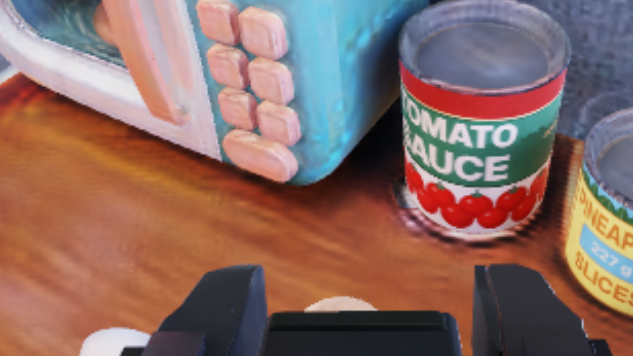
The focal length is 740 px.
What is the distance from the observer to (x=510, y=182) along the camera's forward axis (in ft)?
0.991

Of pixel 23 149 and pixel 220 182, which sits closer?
pixel 220 182

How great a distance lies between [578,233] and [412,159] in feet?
0.252

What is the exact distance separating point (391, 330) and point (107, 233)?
262 millimetres

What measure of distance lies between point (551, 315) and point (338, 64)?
0.163m

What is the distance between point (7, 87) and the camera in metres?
0.433

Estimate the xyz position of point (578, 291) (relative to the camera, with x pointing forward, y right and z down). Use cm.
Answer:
(29.7, 10.7, 4.6)

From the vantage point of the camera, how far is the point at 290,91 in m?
0.294

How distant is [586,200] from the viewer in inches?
10.79

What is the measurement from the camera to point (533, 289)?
0.158m

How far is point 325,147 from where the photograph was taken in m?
0.313

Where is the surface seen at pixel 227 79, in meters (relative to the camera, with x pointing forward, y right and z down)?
(0.306, -0.036, -0.040)

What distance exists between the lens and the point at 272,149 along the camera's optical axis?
0.322m

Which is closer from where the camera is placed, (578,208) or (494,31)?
(578,208)

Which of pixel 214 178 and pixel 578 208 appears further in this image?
pixel 214 178

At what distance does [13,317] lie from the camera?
317mm
